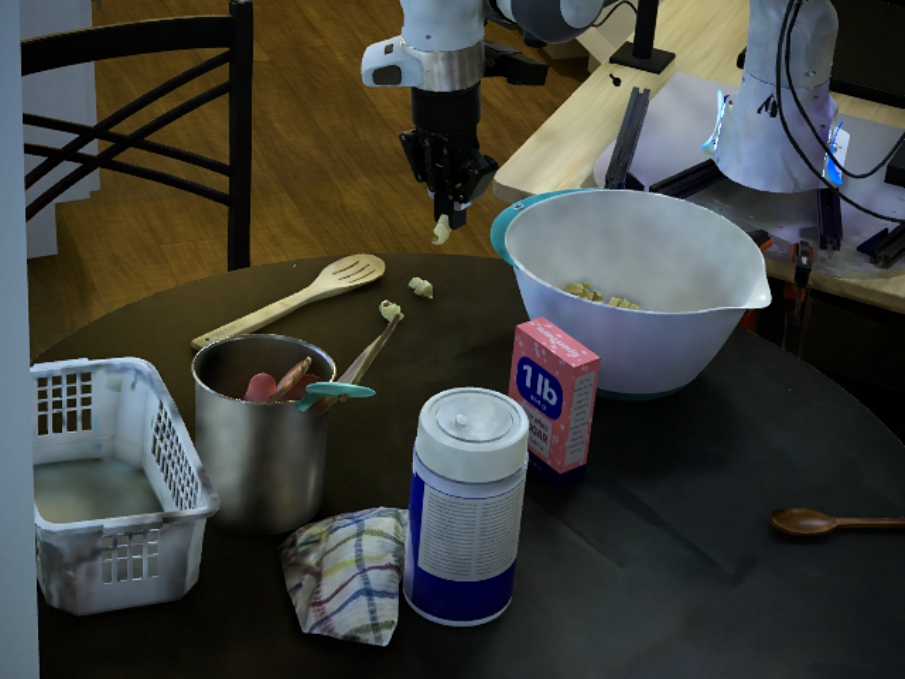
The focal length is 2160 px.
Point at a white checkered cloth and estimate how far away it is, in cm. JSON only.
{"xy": [333, 596], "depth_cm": 207.5}
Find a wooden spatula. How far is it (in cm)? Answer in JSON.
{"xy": [340, 282], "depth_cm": 261.7}
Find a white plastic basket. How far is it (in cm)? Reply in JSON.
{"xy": [115, 536], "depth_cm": 202.3}
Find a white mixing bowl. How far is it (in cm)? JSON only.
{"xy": [652, 268], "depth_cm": 256.5}
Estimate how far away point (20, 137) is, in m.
1.139
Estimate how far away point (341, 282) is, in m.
2.617
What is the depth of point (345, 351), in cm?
250.1
